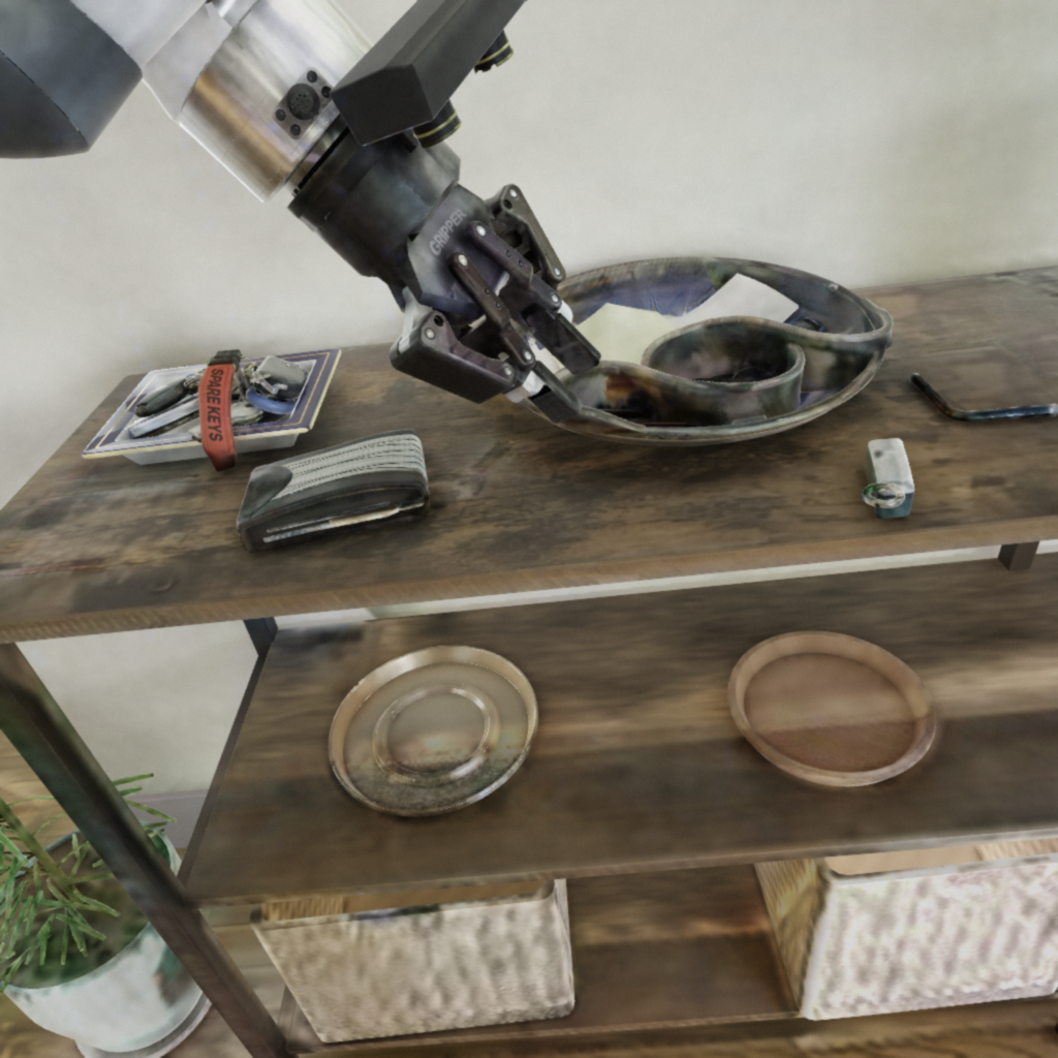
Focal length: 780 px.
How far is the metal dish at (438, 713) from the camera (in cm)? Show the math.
Actual size ≈ 20.4 cm
Opposite edges: (331, 765), (534, 697)
Apparent size = √((534 - 331)² + (765 - 697)²) = 214 px
Depth = focal length × actual size / apparent size = 780 × 20.4 / 214 = 74.4 cm
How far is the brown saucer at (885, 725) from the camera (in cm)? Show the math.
Actual size ≈ 17.9 cm
Opposite edges: (730, 708), (935, 708)
Apparent size = 935 - 730 = 205 px
Depth = focal length × actual size / apparent size = 780 × 17.9 / 205 = 68.1 cm
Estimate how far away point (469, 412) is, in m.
0.585
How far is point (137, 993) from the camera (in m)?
0.858
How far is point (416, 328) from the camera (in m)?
0.358
